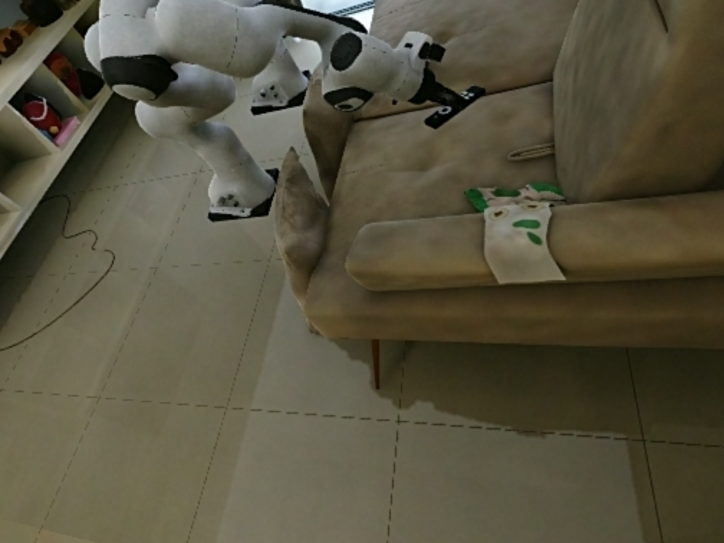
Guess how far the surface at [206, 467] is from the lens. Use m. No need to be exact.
The surface at [206, 467] lies at roughly 1.4 m from the camera.

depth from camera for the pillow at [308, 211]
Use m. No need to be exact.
By my estimate, the pillow at [308, 211] is 1.2 m from the camera.

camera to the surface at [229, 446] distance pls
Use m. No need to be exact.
The surface at [229, 446] is at a depth of 1.4 m.

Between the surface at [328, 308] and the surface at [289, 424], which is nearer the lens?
Of the surface at [328, 308] and the surface at [289, 424], the one nearer the lens is the surface at [328, 308].

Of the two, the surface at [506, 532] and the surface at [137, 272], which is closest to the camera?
Comparing the surface at [506, 532] with the surface at [137, 272], the nearer to the camera is the surface at [506, 532].

